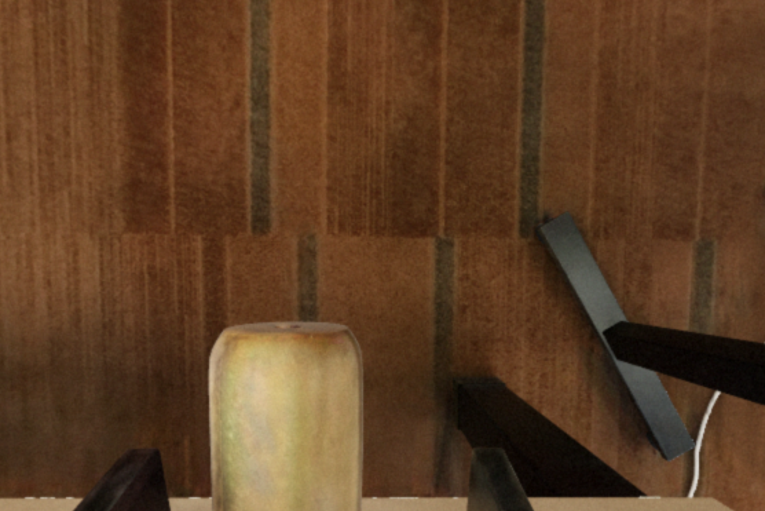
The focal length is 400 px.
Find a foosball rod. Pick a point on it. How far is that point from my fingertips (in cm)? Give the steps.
Where the fingertips would meet: at (321, 453), depth ≈ 10.7 cm
Foosball rod: at (267, 503), depth ≈ 8.1 cm
Ahead = object depth − fingertip depth = 8.1 − 10.7 = -2.6 cm
Right of the fingertips ≈ -0.8 cm
Down from the fingertips ≈ 0.0 cm
Straight-line distance = √(ahead² + right² + down²) = √((-2.6)² + (-0.8)² + 0.0²) = 2.7 cm
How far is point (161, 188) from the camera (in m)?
0.891
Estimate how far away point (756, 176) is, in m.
0.906
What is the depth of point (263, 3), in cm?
86.9
